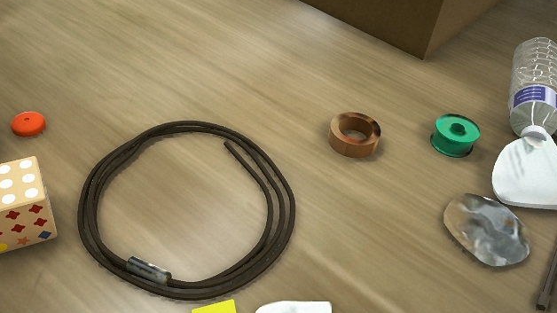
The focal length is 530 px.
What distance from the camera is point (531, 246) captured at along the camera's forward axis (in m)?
0.53

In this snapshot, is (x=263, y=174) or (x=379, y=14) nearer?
(x=263, y=174)

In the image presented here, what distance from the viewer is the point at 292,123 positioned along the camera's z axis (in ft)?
2.07

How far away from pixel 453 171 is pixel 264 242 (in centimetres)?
23.8

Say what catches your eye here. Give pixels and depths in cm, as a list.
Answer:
- cube [19,214]: 44.3 cm
- plastic water bottle [537,105]: 60.7 cm
- coiled dark cable [153,275]: 44.8 cm
- green spool [445,136]: 60.0 cm
- flat oval wrapper [476,214]: 54.3 cm
- brown tape roll [351,151]: 59.0 cm

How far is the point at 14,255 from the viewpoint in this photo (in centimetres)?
46.5

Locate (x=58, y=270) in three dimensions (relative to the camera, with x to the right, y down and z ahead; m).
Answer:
(-0.193, 0.100, 0.458)

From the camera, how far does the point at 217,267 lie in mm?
477

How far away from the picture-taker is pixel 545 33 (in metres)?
0.84

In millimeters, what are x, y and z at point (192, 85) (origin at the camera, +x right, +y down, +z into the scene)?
(-110, -90, 668)

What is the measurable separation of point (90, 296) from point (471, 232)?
358 mm

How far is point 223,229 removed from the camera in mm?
509

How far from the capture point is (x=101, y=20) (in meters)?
0.76

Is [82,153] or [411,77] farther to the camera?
[411,77]

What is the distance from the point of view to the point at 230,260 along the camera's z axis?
1.587ft

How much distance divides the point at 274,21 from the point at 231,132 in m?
0.27

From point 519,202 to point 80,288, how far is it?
17.09 inches

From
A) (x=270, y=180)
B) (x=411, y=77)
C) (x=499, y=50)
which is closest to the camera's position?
(x=270, y=180)
